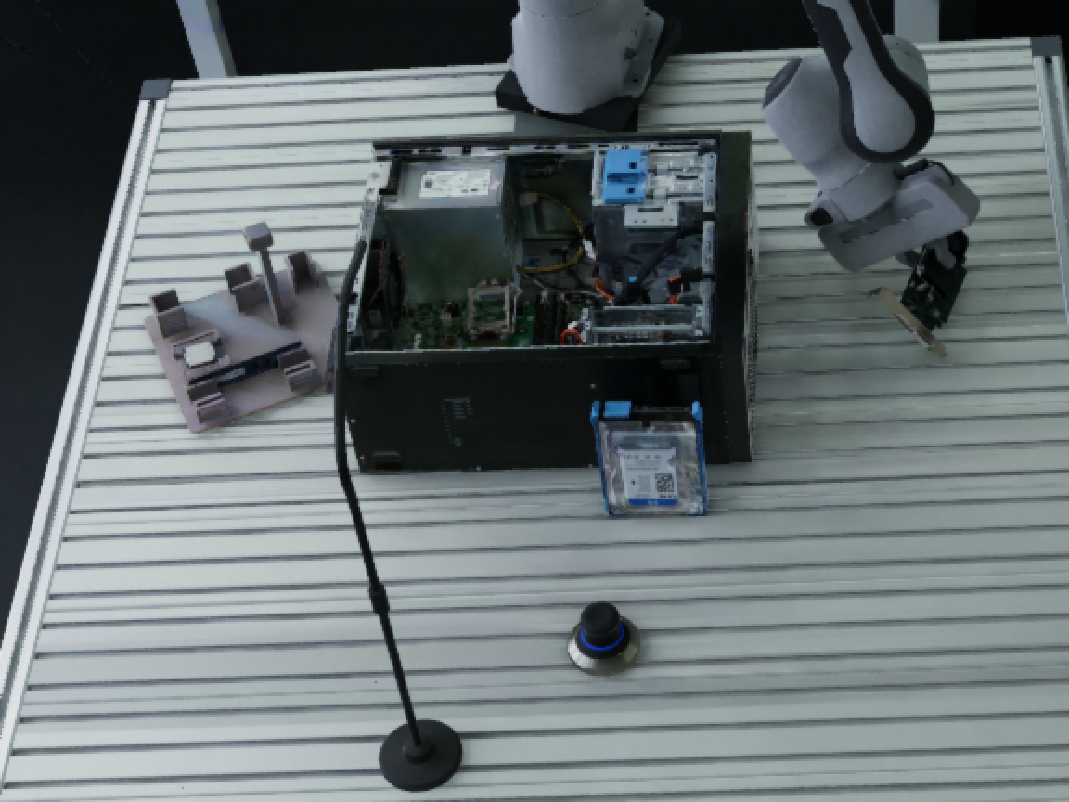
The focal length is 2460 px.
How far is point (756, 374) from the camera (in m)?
2.773
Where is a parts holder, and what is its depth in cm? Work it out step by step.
Location: (273, 314)
Opposite edges: (159, 360), (330, 288)
Apparent span = sqrt((330 - 159)**2 + (360 - 288)**2) = 186 px
Actual span ~ 21.7 cm
Depth = focal length * actual span / apparent span = 2460 * 21.7 / 186 = 287.0 cm
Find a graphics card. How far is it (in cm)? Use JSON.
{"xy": [927, 288], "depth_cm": 279.5}
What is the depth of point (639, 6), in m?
3.125
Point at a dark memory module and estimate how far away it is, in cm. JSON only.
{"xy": [232, 370], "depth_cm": 281.0}
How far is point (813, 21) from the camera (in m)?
2.569
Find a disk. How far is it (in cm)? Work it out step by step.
Location: (635, 472)
Opposite edges: (597, 458), (704, 458)
Apparent span = 704 - 597 = 107 px
Actual span ~ 11.7 cm
Depth = focal length * actual span / apparent span = 2460 * 11.7 / 107 = 269.0 cm
